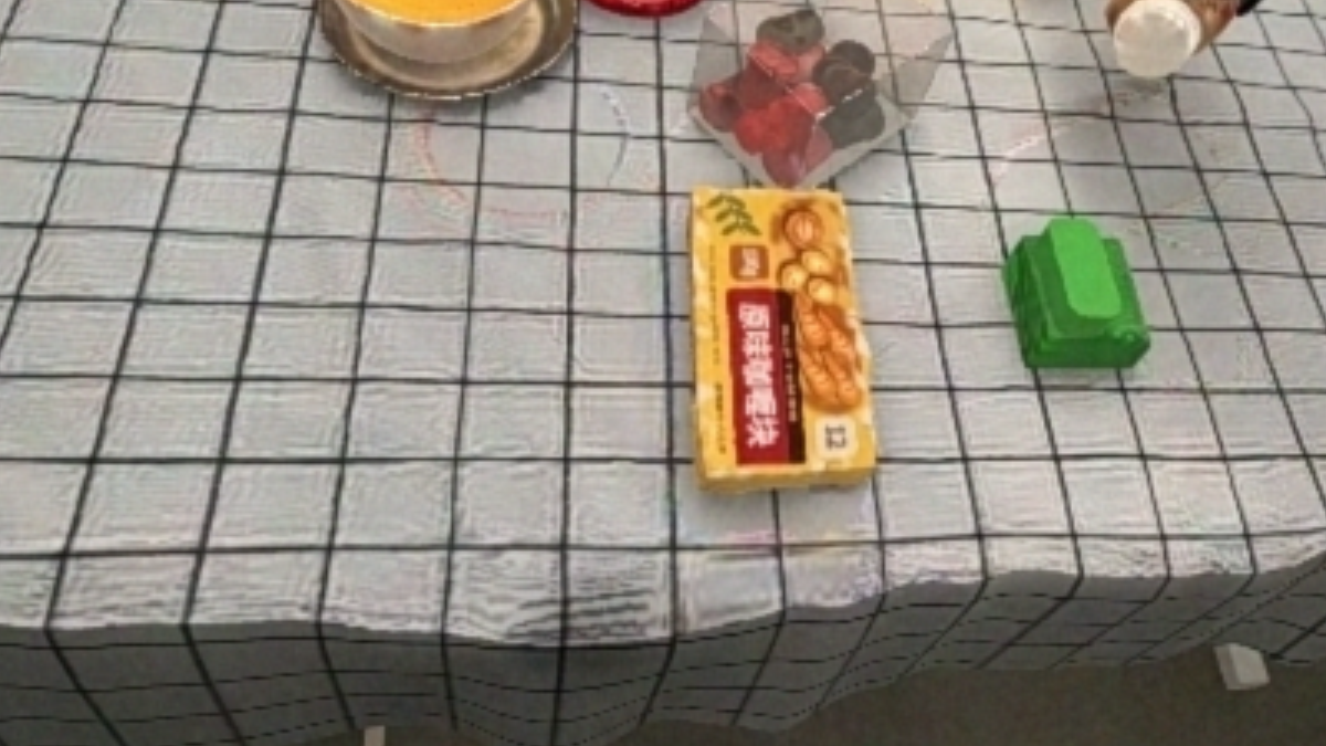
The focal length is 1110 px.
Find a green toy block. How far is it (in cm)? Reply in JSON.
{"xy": [1069, 290], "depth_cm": 54.0}
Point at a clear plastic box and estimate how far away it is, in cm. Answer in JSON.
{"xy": [757, 81], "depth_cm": 56.3}
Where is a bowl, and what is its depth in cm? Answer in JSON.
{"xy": [442, 34], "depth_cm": 55.6}
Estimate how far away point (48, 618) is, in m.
0.423
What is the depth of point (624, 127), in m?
0.613
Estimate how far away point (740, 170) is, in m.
0.613
